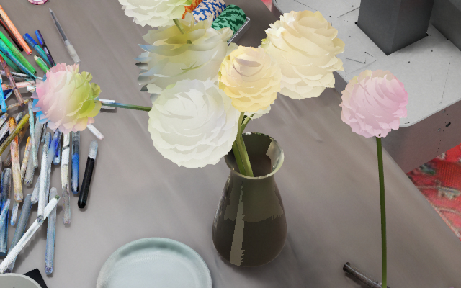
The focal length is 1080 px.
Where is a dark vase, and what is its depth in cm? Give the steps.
Location: (254, 215)
Edge pixels: (218, 199), (281, 199)
Span in pixels = 281 - 218 = 63 px
Actual span: about 8.5 cm
Depth = focal length * actual span / span in pixels = 1080 * 8.5 / 63 = 145.7 cm
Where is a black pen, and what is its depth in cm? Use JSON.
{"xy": [91, 151], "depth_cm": 160.2}
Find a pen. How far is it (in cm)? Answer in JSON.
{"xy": [34, 157], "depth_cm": 158.4}
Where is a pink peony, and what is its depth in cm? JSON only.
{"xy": [380, 106], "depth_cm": 127.6}
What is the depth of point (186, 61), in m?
1.327
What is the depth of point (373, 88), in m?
1.281
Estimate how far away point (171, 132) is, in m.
1.245
